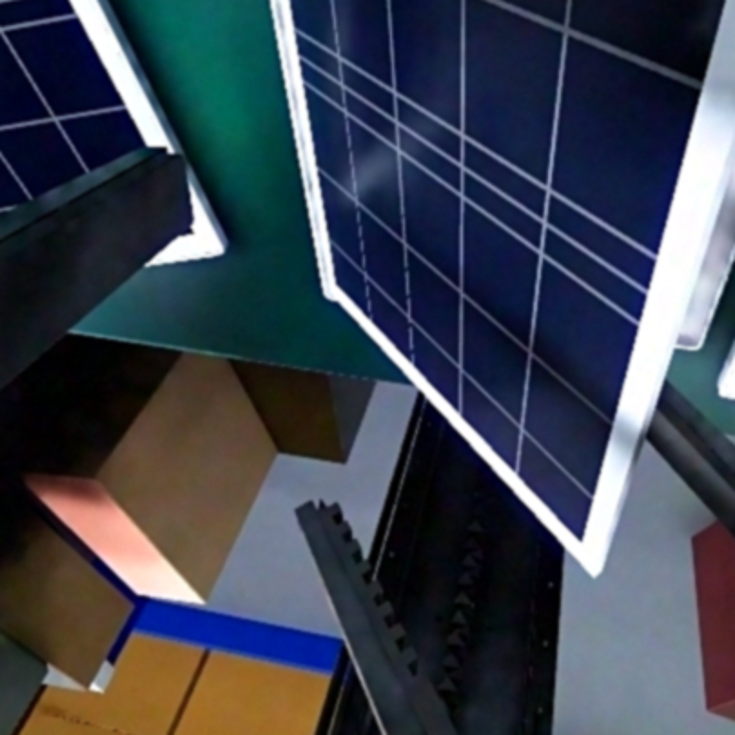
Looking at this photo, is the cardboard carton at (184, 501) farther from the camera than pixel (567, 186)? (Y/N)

Y

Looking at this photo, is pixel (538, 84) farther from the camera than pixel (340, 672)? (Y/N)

N

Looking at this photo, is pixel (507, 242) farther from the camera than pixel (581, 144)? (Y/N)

Y

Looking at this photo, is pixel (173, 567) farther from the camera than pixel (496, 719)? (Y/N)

Y

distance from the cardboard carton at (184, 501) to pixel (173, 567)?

0.08 m

